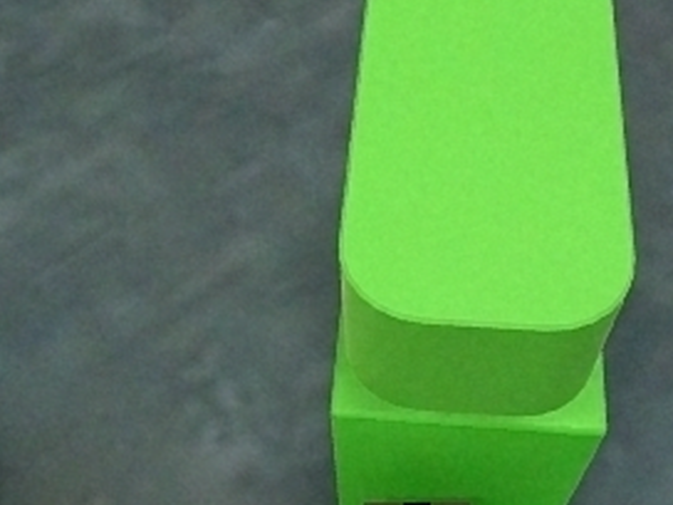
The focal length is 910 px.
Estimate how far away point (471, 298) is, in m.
0.086
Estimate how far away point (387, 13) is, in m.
0.106
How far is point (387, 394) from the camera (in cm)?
10.1
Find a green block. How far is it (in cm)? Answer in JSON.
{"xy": [538, 238], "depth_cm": 9.0}
